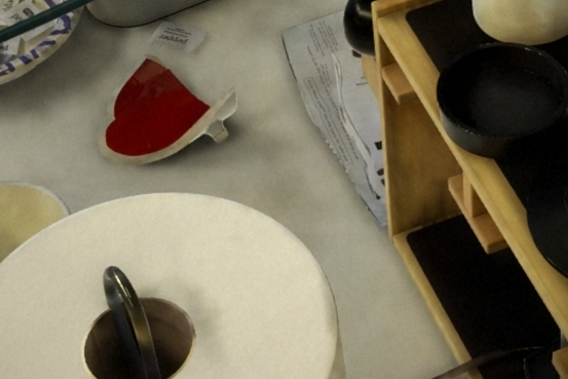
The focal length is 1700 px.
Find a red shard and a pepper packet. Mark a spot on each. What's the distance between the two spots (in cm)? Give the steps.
Red shard: at (150, 107), depth ≈ 115.4 cm
Pepper packet: at (191, 36), depth ≈ 121.9 cm
Offset in the image plane ≈ 5.1 cm
Depth offset = 121.9 − 115.4 = 6.5 cm
Straight-line distance = √(offset in the image plane² + depth offset²) = √(5.1² + 6.5²) = 8.3 cm
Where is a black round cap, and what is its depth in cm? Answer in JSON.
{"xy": [497, 91], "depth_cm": 88.4}
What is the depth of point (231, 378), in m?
0.607
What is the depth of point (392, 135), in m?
1.002
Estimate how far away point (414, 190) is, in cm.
104.1
